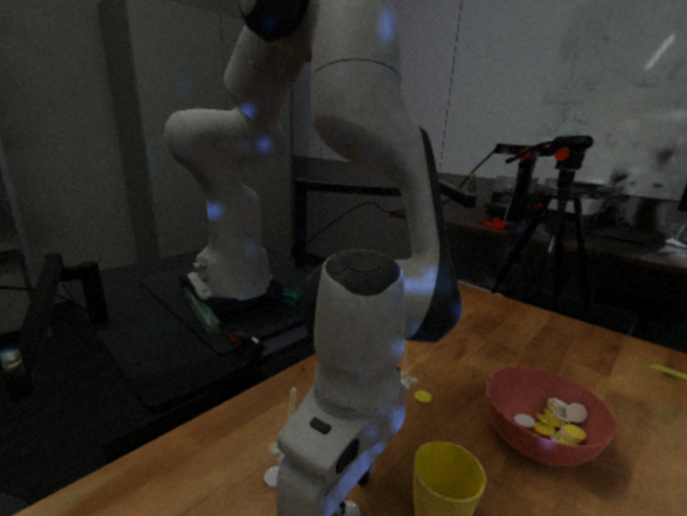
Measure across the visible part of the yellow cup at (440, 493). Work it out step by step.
True size ≈ 7.2 cm
Opposite edges: (413, 493), (482, 493)
Size in pixels = 482 - 413 = 69 px
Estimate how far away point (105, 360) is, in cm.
192.3
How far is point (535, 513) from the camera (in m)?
0.446
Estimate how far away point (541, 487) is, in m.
0.480
